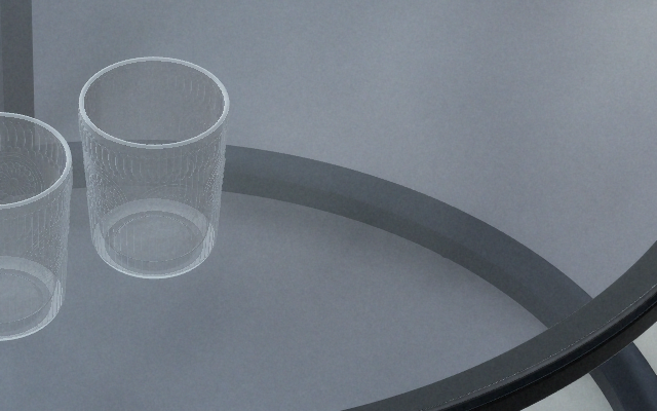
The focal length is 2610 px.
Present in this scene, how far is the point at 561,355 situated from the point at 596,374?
61.6 cm

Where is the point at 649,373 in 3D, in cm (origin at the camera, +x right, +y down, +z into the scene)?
(24.2, 12.6, 196.2)

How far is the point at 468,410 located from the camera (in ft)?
4.41

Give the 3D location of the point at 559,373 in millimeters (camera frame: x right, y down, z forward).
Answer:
(122, 88, 1372)

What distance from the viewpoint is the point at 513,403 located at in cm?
136.1

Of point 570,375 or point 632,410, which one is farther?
point 632,410

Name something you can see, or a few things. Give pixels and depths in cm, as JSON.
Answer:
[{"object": "clear glass tumbler", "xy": [163, 208], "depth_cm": 136.2}]

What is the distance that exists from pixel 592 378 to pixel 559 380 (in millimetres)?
615

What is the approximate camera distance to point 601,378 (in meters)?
1.97

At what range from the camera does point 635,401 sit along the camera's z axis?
1.94 m

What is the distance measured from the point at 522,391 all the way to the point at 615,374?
2.009 ft

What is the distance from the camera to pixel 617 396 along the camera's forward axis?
1945mm

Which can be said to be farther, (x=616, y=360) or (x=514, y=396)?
(x=616, y=360)

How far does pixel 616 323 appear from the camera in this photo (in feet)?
4.55

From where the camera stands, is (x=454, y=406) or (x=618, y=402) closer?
(x=454, y=406)

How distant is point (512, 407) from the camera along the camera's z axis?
136.2 cm

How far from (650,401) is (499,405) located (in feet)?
1.99

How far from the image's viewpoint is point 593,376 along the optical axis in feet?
6.50
